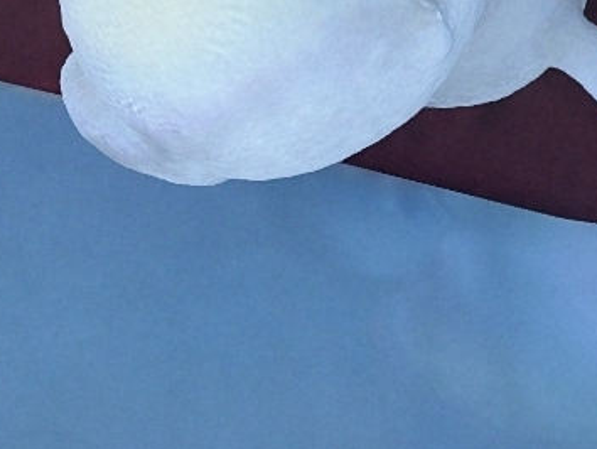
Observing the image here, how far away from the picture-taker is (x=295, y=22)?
13.8 centimetres

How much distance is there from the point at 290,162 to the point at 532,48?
0.131 metres

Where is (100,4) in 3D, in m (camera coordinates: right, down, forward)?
(-0.036, -0.040, 0.145)

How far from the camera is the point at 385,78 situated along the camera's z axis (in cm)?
15.1

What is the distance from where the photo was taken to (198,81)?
145mm

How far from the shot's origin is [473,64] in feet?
0.866

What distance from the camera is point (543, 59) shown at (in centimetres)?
26.9

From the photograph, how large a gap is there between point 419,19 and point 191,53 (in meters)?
0.040

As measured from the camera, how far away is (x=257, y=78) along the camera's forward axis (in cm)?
14.4

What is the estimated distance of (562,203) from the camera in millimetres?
380

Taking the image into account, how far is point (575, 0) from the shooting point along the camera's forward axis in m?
0.264

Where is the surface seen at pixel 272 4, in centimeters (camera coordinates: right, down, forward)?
(-0.4, -3.7, 13.6)

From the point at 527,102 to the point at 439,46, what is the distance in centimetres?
21.7

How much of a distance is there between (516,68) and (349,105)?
13.2cm

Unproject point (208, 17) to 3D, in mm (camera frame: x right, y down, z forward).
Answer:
(-15, -35, 137)

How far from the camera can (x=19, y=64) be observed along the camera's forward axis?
37.9 cm
